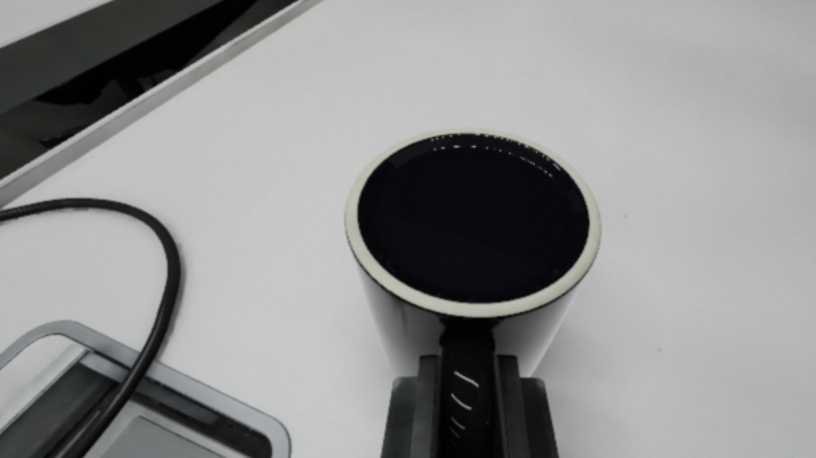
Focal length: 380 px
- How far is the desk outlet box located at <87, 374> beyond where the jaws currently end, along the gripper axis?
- 4.5 cm.
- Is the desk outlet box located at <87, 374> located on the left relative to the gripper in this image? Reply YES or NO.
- YES.
